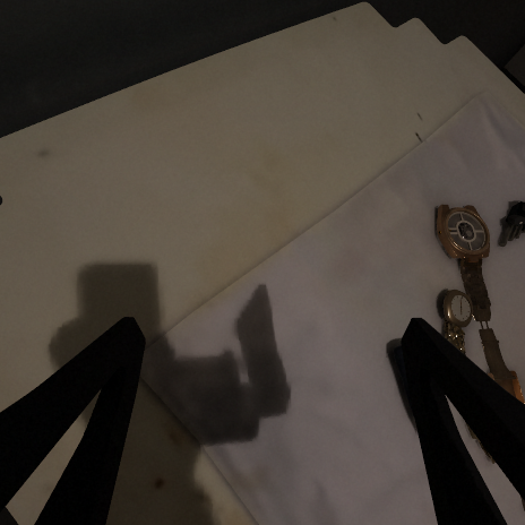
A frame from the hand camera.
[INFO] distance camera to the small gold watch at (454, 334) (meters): 0.272
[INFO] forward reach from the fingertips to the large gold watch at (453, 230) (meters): 0.192
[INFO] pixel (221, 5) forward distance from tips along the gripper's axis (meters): 0.376
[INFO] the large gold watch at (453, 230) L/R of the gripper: right
